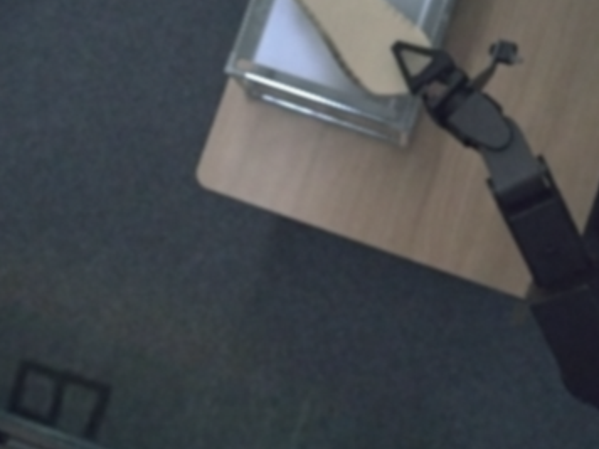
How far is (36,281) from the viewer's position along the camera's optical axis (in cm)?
256.1

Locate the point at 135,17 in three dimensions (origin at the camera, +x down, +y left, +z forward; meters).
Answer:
(-0.442, 0.350, 2.561)

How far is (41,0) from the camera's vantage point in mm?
2584

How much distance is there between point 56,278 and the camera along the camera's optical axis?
8.388ft

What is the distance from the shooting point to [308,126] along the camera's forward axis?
74.27 inches

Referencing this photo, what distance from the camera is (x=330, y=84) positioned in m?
1.690

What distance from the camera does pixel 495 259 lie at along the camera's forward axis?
185.0 centimetres

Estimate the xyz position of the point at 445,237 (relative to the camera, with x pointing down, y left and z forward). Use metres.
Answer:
(0.021, -0.225, 1.859)

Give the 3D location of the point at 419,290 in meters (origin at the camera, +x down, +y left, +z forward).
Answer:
(0.135, -0.248, 2.478)

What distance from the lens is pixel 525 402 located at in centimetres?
244.8

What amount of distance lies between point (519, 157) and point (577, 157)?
1.336ft

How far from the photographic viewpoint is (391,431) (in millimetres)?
2473

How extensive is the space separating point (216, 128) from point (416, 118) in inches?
12.44

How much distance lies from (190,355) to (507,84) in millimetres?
990

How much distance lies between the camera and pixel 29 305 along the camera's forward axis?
256.0cm

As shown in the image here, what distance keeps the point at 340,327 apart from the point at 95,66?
0.762 metres

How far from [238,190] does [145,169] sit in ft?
2.283

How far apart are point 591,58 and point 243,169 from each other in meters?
0.569
